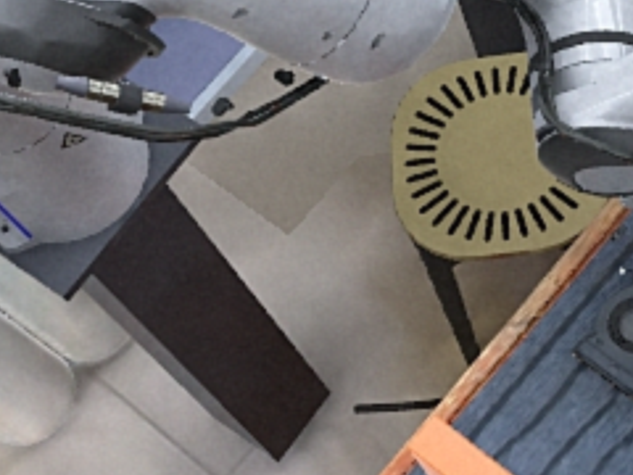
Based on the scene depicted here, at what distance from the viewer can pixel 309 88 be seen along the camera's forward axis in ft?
3.614

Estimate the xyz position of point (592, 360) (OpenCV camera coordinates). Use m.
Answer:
(0.228, 0.102, 1.409)

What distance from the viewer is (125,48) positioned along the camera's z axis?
100.8cm

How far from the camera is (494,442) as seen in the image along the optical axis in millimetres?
1415

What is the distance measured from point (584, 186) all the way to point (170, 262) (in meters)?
0.691

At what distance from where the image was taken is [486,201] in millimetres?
1893

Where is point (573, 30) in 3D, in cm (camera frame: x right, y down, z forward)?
(17.9, -14.5, 118.5)

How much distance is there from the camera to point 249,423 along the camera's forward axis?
2.130 meters

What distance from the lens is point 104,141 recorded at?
5.044 feet

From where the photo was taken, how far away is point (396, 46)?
3.393 feet

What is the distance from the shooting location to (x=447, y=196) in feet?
6.276

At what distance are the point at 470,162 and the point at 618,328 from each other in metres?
0.532

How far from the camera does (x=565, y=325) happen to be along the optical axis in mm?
1440

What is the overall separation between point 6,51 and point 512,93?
1.028 meters

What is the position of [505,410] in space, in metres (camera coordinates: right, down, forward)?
(0.157, 0.145, 1.424)
